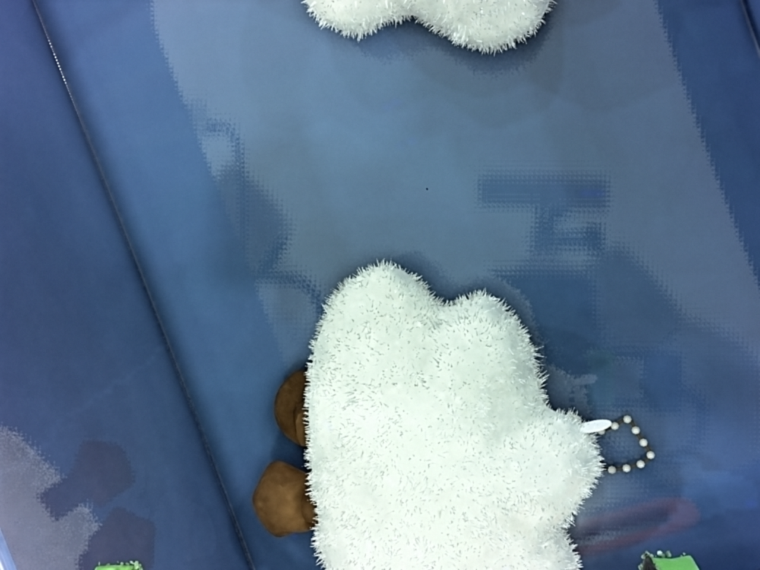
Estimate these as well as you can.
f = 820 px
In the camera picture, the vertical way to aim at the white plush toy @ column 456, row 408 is up.
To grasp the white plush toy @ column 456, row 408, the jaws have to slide right.
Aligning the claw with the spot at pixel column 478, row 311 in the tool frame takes 2.2 centimeters to the right and 3.2 centimeters up.
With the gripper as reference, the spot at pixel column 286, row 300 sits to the left.
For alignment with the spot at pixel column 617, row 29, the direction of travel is right.
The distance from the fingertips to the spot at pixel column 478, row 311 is 6.4 centimeters.
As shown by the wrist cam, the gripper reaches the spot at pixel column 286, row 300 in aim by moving up.
